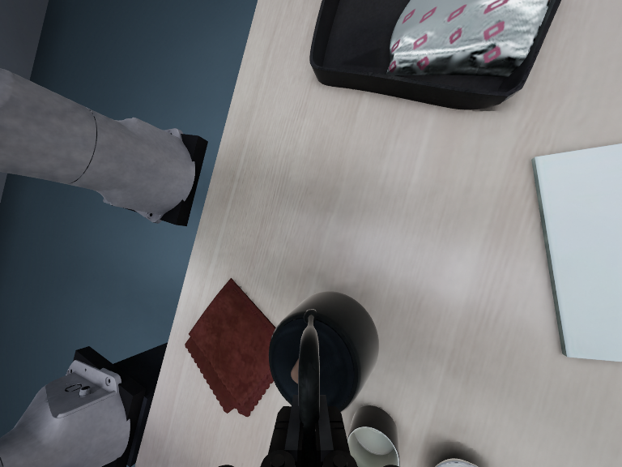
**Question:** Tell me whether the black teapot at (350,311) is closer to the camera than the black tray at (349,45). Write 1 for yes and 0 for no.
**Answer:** 1

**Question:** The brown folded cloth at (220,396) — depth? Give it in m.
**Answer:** Close to 0.374 meters.

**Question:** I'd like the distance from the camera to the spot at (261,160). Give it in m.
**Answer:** Somewhere near 0.387 meters.

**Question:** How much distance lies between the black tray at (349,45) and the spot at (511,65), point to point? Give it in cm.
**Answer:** Just about 21.3 centimeters.

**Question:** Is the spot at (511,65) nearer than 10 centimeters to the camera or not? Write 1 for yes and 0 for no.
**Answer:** 0

